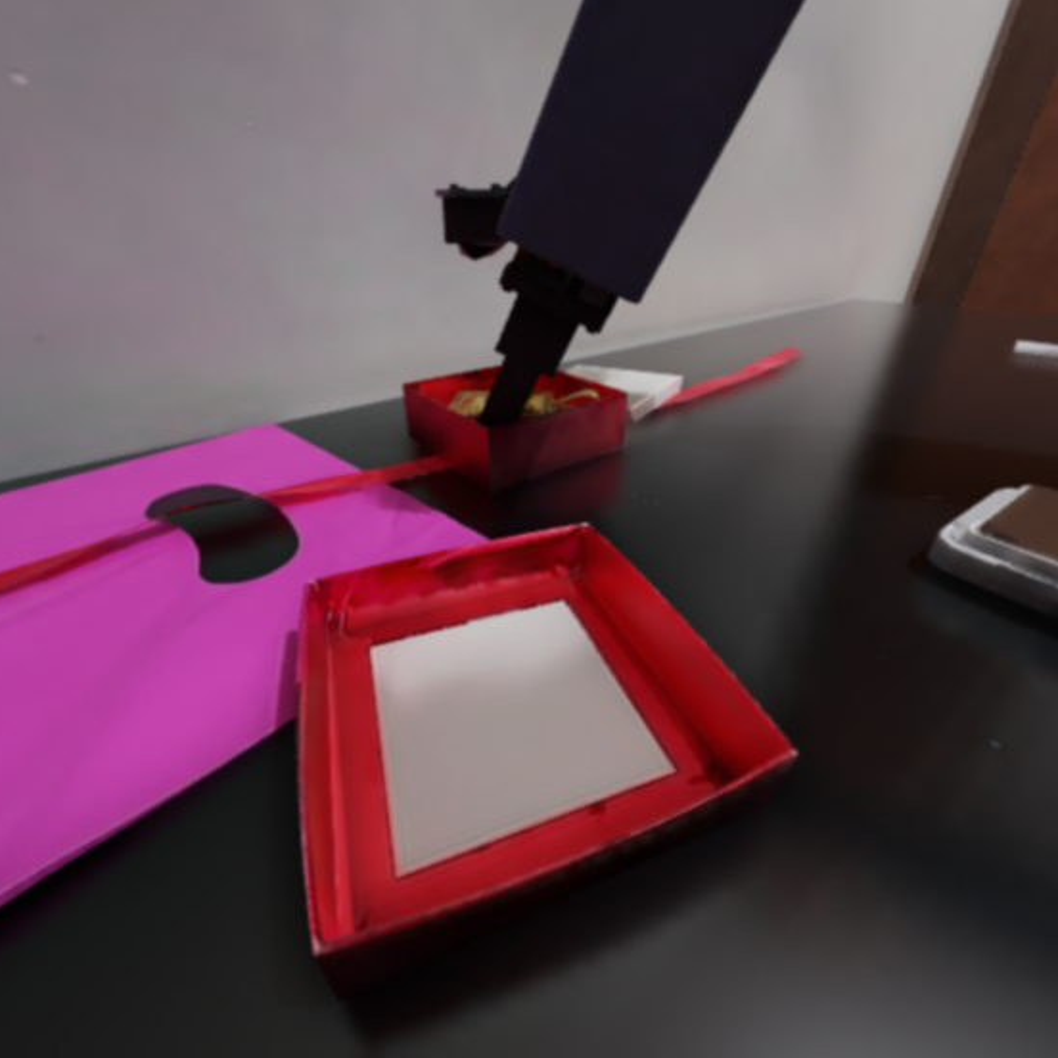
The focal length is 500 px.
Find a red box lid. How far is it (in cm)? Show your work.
Position in the image: (485, 748)
Edges: (299, 803), (687, 624)
Span in the image = √((687 − 299)² + (803 − 624)²) = 427 px
Physical span ≈ 8.4 cm
Distance from the camera = focal length × physical span / span in the image = 500 × 8.4 / 427 = 9.8 cm
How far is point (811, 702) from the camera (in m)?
0.11
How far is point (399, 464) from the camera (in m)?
0.22
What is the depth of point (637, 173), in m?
0.12
